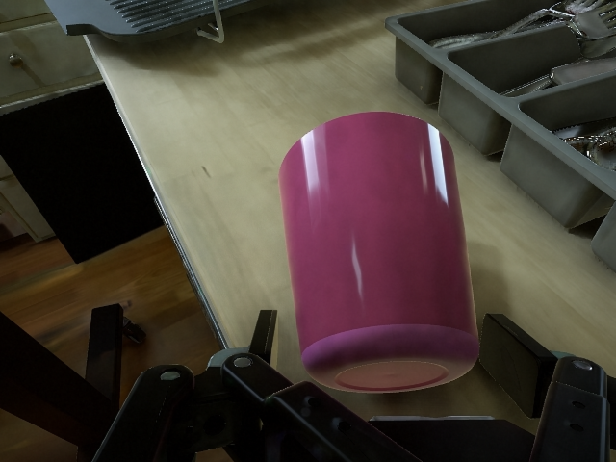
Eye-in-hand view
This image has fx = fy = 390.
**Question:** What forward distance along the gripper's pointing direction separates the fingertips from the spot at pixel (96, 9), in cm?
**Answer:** Roughly 23.7 centimetres.

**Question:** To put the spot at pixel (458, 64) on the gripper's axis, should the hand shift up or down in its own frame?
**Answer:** The gripper should go up.

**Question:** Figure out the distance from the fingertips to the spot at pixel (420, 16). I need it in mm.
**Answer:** About 229 millimetres straight-line.

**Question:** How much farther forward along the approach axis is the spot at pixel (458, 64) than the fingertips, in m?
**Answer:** Looks like 0.109 metres.

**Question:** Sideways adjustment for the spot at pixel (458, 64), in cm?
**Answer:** 7.1 centimetres right, roughly.

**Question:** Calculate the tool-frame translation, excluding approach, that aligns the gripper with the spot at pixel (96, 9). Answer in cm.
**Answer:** Shift 21.4 centimetres left and 19.5 centimetres up.

